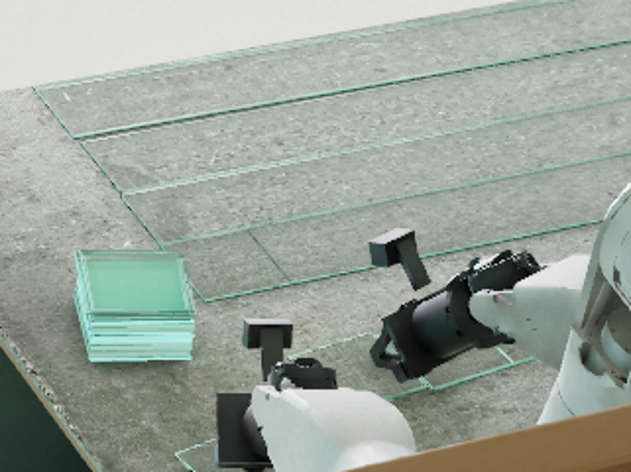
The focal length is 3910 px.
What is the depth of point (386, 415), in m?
3.380
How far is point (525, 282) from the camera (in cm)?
359.1
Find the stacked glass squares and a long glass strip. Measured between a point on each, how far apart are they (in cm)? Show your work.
Stacked glass squares: at (111, 286), depth ≈ 378.9 cm
Long glass strip: at (354, 67), depth ≈ 427.7 cm
Gap across the image ≈ 34.9 cm
Depth gap = 427.7 − 378.9 = 48.8 cm
Distance = √(gap across the image² + depth gap²) = √(34.9² + 48.8²) = 60.0 cm
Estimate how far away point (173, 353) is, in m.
3.804
